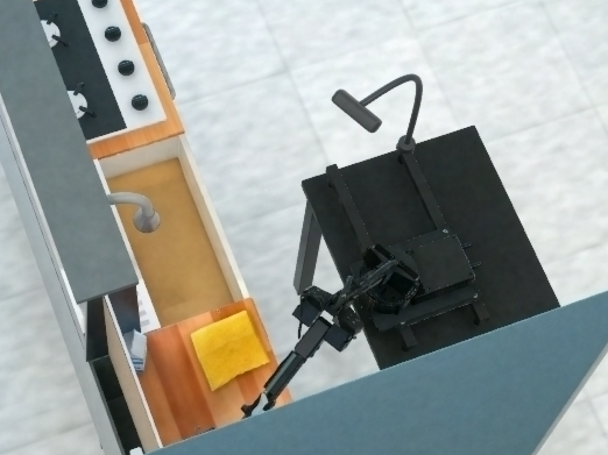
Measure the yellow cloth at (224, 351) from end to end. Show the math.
Physical size ≈ 11.4 cm
Edges: (199, 362), (259, 336)
Size in the image = √((259 - 199)² + (362 - 336)²) = 65 px
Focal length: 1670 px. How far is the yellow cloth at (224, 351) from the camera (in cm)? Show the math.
Depth = focal length × physical size / size in the image = 1670 × 11.4 / 65 = 292.9 cm
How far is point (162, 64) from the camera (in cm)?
315.6
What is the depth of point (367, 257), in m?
2.80
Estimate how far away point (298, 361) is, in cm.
258.8
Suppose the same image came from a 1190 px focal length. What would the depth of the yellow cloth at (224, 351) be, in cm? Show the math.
Depth = focal length × physical size / size in the image = 1190 × 11.4 / 65 = 208.7 cm
